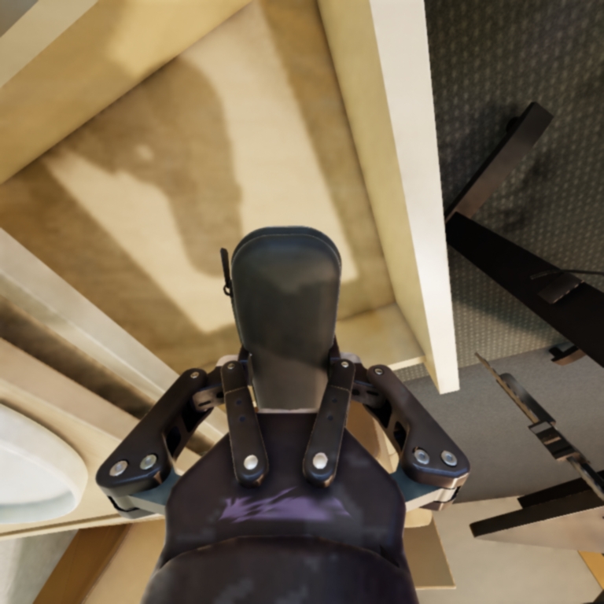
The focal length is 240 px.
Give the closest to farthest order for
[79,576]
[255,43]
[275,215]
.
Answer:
[255,43], [275,215], [79,576]

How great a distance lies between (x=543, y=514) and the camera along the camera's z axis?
11.64 inches

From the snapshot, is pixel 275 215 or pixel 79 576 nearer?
pixel 275 215

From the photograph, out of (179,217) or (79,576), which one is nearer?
(179,217)

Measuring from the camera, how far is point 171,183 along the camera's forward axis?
240 millimetres

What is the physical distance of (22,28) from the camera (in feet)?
0.372

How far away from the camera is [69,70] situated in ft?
0.460

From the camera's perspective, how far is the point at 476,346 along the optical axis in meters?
1.184

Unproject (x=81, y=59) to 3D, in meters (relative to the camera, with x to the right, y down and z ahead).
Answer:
(-0.126, -0.139, 0.137)

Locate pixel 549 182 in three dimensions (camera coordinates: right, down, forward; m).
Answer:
(0.770, -0.373, 0.745)

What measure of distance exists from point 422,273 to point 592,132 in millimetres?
998

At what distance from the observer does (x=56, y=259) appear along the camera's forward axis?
28.9 centimetres

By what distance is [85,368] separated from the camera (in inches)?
7.79

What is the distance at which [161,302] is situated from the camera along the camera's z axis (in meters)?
0.328

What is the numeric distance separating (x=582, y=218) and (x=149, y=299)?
1.288 meters

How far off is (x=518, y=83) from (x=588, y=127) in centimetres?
25.8

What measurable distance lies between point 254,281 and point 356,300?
23.1cm
